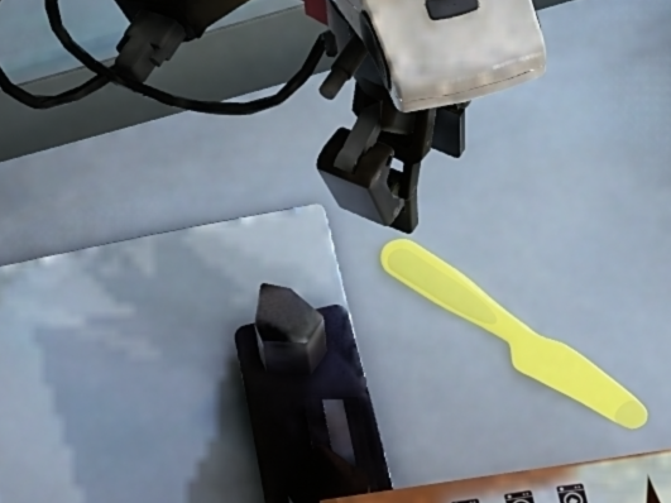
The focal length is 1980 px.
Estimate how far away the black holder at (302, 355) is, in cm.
100.6
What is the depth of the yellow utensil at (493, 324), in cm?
107.9
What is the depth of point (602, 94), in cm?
113.3
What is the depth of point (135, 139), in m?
1.11
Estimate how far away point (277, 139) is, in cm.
111.0
